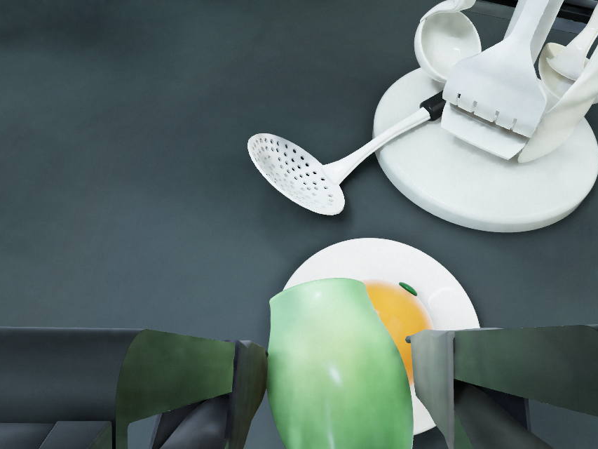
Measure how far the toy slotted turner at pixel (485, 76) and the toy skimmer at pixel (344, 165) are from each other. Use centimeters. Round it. 10 cm
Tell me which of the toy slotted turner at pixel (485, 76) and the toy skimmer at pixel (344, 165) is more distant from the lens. the toy skimmer
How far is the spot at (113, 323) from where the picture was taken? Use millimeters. 251 mm
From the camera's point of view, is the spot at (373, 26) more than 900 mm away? nope
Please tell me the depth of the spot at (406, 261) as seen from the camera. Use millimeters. 260 mm
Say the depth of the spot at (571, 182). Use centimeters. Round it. 28 cm
